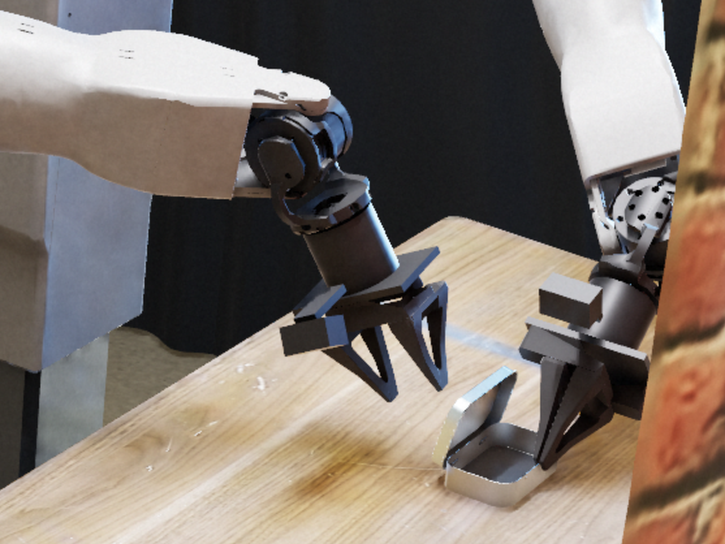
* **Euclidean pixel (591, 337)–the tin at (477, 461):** 0.13 m
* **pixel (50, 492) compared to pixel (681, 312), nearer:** pixel (681, 312)
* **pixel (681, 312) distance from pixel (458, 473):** 1.23 m
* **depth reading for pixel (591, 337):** 2.42 m
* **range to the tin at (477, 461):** 2.45 m
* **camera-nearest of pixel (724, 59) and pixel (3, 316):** pixel (724, 59)
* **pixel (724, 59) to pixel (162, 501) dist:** 1.25 m
